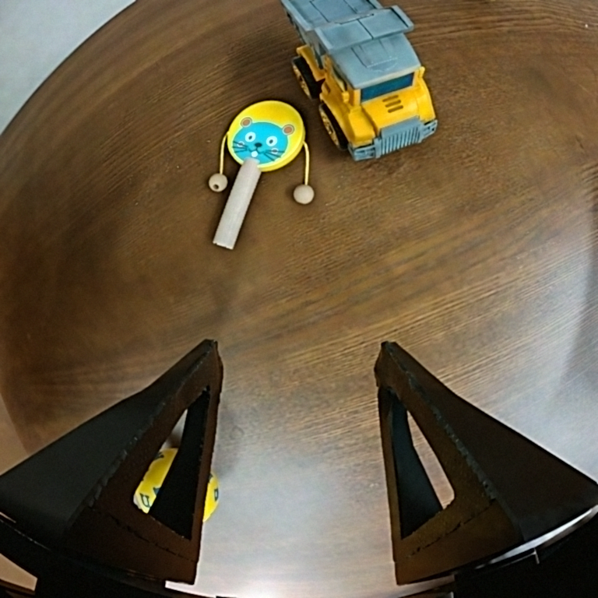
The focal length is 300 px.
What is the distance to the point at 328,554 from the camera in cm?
20.9

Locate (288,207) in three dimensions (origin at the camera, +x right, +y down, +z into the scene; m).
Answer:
(-0.007, -0.058, 0.188)

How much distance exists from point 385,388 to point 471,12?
0.977 ft

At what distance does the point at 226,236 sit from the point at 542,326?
0.726 ft

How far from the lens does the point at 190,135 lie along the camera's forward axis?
195 mm

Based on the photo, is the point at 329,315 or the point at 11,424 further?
the point at 11,424

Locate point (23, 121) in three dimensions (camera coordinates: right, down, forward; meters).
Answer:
(-0.362, -0.233, 0.234)

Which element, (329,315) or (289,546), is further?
(289,546)

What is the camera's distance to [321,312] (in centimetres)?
19.0

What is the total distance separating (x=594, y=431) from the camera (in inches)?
6.19

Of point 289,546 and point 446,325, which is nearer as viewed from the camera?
point 446,325

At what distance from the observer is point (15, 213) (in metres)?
0.24

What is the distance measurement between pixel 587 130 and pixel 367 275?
230 millimetres

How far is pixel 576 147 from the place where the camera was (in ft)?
0.47

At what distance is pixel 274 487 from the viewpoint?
0.686 feet

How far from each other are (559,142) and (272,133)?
213mm

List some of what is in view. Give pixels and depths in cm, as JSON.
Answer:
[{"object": "yellow rattle drum", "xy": [255, 148], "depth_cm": 17.7}]

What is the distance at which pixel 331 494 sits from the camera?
7.93 inches
